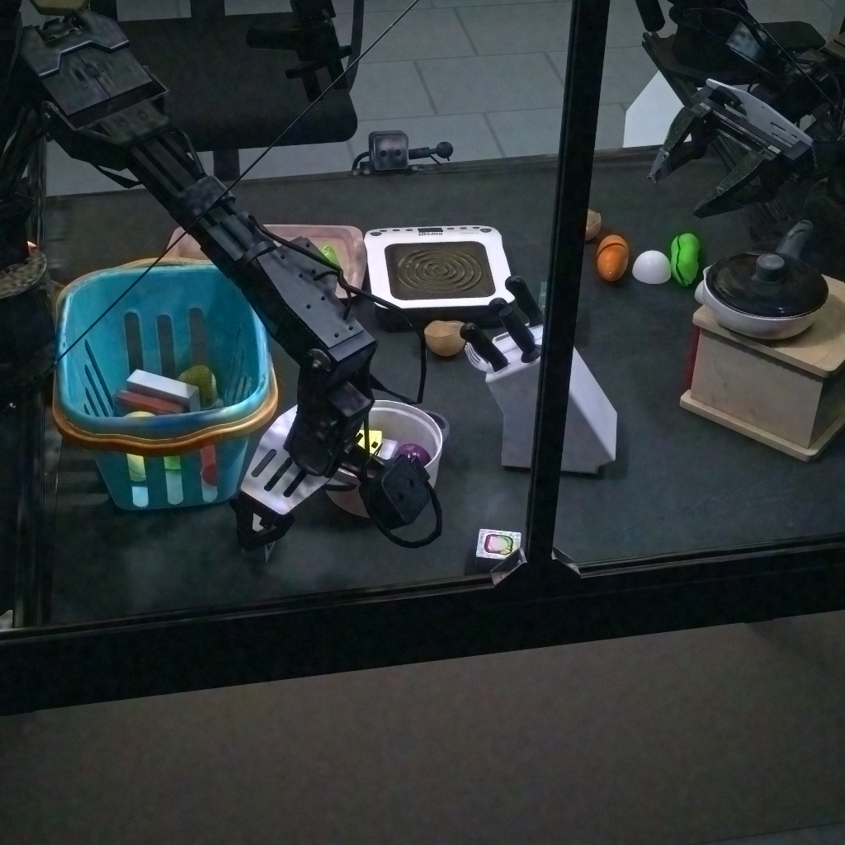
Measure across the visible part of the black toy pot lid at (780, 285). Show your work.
True size ≈ 11.4 cm
Edges: (706, 285), (827, 285)
Size in the image = 827 - 706 = 121 px
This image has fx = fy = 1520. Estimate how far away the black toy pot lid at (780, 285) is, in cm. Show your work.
Distance = focal length · true size / size in the image = 1520 · 11.4 / 121 = 143.2 cm
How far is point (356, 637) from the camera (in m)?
1.296
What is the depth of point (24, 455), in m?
1.419
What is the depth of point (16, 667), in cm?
124.3
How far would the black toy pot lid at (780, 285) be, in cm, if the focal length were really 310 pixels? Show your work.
Distance = focal length · true size / size in the image = 310 · 11.4 / 121 = 29.2 cm
